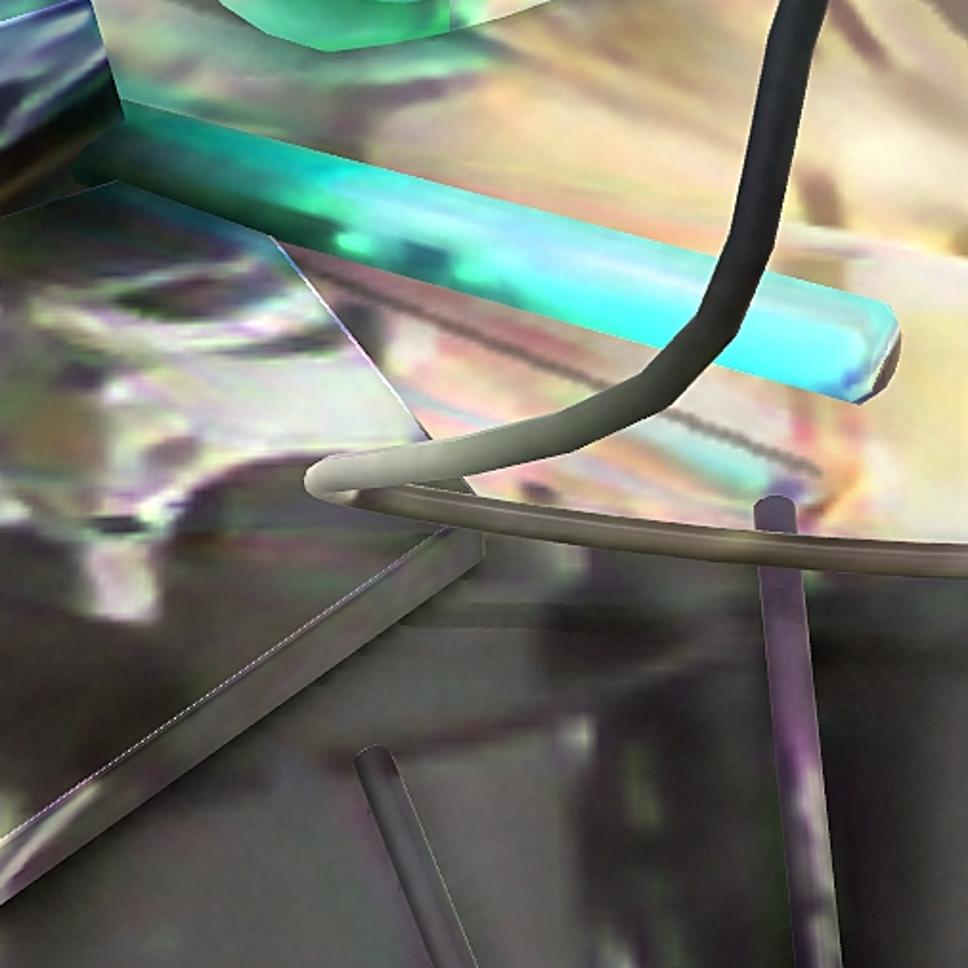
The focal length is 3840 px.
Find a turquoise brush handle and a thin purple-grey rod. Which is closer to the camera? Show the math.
Turquoise brush handle: pixel (286, 196), depth ~ 49.3 cm
Thin purple-grey rod: pixel (821, 940), depth ~ 42.8 cm
Compare the depths: 42.8 < 49.3
Closer to the camera: thin purple-grey rod
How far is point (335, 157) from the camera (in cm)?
49.4
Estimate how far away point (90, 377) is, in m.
0.48
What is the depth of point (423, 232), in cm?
48.2
